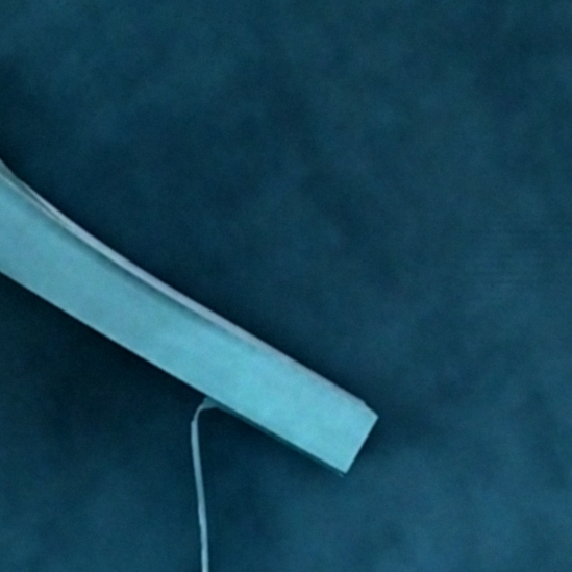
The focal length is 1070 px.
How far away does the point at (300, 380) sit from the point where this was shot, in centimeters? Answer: 12.4
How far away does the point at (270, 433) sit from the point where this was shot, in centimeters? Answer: 12.7
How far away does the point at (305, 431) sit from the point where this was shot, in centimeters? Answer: 12.4
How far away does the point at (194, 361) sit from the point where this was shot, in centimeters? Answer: 12.4
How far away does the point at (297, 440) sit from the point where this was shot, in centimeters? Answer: 12.4
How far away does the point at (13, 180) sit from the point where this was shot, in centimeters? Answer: 12.8
